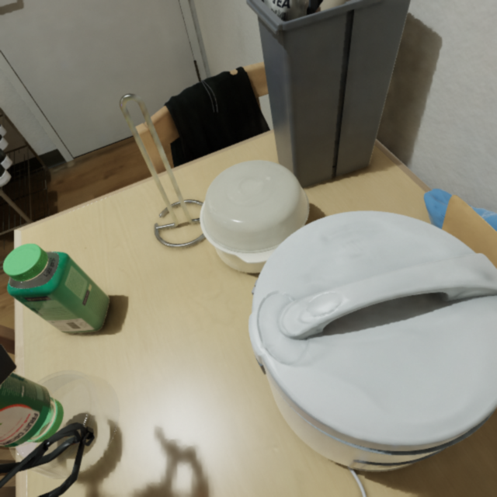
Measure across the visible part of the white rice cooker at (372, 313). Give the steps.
True size ≈ 28.9 cm
Edges: (372, 211), (372, 471)
Size in pixels = 471 − 211 = 260 px
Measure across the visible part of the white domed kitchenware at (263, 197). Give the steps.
True size ≈ 18.6 cm
Edges: (212, 239), (293, 174)
Size in pixels = √((293 − 212)² + (239 − 174)²) = 104 px
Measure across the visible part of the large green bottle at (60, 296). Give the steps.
True size ≈ 10.5 cm
Edges: (40, 317), (85, 272)
Size in pixels = √((85 − 40)² + (317 − 272)²) = 64 px
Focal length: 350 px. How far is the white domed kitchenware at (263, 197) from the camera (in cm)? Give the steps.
Depth = focal length × true size / size in pixels = 350 × 18.6 / 104 = 62.6 cm
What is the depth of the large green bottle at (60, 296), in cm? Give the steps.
Depth = focal length × true size / size in pixels = 350 × 10.5 / 64 = 57.4 cm
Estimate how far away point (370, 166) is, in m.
0.814
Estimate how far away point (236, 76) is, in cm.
93.3
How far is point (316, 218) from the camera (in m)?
0.747
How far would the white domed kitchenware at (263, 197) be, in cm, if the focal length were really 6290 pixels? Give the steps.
Depth = focal length × true size / size in pixels = 6290 × 18.6 / 104 = 1124.9 cm
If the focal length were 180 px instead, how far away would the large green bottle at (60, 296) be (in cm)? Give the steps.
Depth = focal length × true size / size in pixels = 180 × 10.5 / 64 = 29.5 cm
